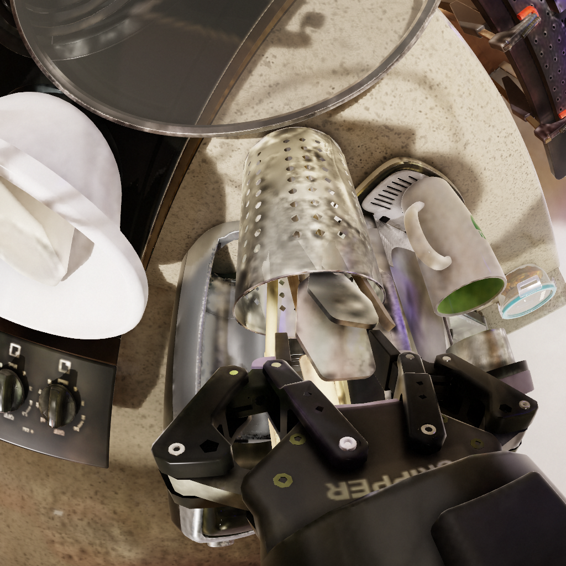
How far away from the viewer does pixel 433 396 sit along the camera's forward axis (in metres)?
0.084

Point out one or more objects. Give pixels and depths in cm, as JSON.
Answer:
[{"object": "stove knob", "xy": [57, 397], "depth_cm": 21.9}, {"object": "coffeemaker drip tray", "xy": [389, 200], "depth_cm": 32.4}, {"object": "white mug", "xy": [431, 236], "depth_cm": 25.5}]

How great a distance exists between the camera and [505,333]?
20.0 cm

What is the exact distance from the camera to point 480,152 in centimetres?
26.8

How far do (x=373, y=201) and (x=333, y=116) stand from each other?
121 mm

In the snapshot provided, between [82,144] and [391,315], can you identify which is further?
[391,315]

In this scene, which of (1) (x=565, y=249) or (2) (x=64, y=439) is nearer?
(2) (x=64, y=439)

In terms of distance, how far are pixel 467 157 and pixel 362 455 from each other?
1.203 ft

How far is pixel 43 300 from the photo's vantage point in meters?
0.231

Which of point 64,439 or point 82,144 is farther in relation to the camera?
point 64,439

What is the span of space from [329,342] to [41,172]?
0.162 meters

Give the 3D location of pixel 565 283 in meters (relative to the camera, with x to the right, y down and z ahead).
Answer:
(0.755, 0.001, 0.471)

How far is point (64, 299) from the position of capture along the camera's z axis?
0.238 meters

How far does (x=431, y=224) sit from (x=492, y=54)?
1.236m

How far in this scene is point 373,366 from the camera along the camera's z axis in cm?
13.3

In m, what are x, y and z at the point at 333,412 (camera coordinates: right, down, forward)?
(0.016, 0.041, 0.081)

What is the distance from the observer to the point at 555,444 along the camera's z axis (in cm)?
37.9

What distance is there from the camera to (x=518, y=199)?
32.6 cm
